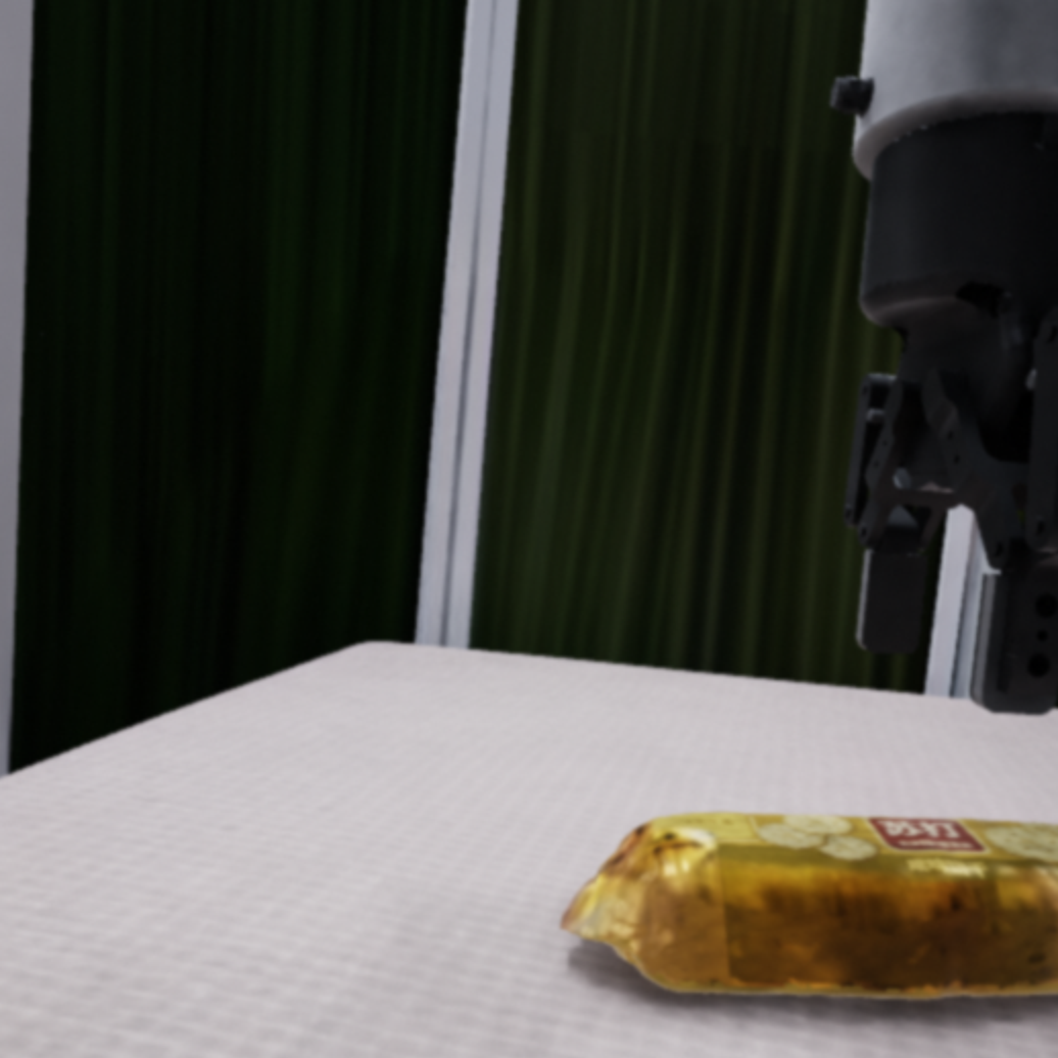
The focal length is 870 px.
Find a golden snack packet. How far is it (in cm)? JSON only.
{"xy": [1024, 926], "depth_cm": 26.6}
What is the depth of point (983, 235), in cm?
23.8
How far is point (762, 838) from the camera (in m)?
0.274
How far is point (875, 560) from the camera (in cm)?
32.1
